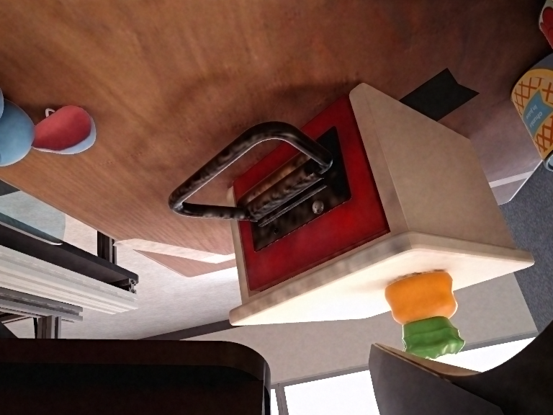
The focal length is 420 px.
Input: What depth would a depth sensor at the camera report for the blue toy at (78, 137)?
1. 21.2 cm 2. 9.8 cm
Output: 1.
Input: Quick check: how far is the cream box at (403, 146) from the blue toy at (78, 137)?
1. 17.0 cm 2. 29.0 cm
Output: 1.
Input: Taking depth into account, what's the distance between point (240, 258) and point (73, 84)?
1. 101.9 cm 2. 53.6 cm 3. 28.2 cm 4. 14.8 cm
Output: 4.
